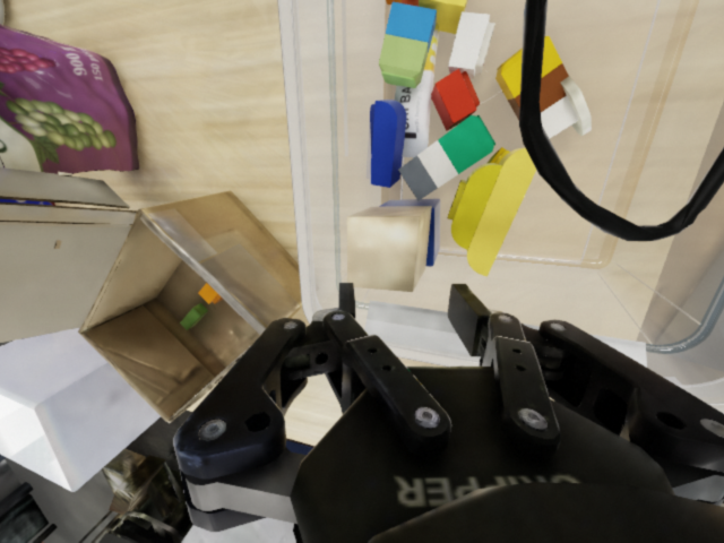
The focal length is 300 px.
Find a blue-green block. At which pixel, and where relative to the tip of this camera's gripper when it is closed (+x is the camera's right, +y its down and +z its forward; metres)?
[401, 36], offset (0.006, -0.181, 0.047)

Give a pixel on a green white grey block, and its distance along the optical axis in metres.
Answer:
[466, 135], 0.233 metres

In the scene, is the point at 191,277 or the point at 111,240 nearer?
the point at 111,240

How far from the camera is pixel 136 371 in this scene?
37.7 cm

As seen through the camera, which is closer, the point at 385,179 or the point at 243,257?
the point at 385,179

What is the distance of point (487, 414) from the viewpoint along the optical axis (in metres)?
0.078

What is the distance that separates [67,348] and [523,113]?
616 millimetres

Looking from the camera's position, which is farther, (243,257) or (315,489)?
(243,257)

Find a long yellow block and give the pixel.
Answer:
(481, 229)

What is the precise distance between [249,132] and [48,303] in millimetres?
262

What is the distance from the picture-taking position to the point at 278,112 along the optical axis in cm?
30.5

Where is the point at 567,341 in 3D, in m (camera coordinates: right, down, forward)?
(0.074, 0.025, 0.110)

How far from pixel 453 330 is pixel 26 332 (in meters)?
0.427

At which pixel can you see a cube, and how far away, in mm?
[386,252], 213 mm

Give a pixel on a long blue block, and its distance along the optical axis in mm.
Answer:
[385,174], 256 mm

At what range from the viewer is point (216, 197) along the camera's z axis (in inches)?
12.95

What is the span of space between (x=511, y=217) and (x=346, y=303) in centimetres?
14.8

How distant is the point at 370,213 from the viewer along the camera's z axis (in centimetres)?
22.2

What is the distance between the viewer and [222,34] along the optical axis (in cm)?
29.5

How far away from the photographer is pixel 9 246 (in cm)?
21.9

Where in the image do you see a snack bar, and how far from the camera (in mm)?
(410, 96), 249 mm

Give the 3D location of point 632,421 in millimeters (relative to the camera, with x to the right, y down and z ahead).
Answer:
(73, 40, 81)

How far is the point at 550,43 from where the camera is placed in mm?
196
